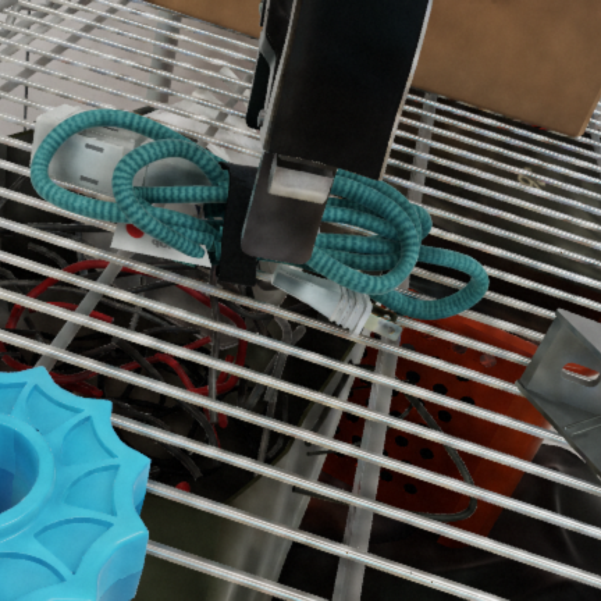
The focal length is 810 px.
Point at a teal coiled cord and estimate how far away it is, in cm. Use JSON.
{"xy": [109, 149], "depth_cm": 29.7}
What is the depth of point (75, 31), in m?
0.487
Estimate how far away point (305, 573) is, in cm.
66.5
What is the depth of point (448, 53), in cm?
51.6
